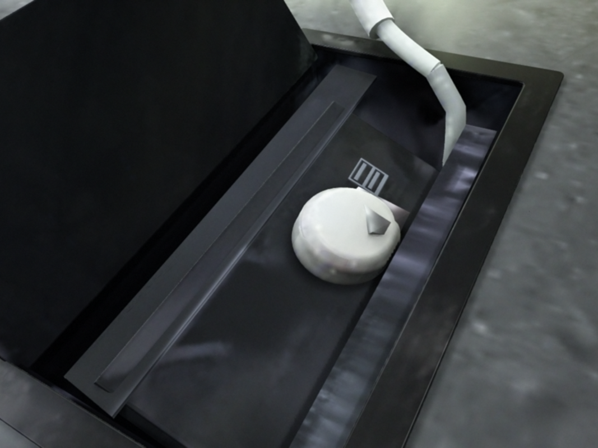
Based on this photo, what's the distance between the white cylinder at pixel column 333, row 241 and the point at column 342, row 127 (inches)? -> They're about 2.8 inches apart.
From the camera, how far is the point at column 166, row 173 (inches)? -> Close to 8.4 inches.
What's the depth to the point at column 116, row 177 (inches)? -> 7.9 inches.
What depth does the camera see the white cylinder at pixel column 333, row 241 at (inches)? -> 7.6 inches.
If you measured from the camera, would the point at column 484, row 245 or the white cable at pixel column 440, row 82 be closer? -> Closer: the point at column 484, row 245
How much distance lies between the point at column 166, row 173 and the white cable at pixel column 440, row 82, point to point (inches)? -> Just about 5.0 inches.
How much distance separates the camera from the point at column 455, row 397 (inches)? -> 5.7 inches from the camera.
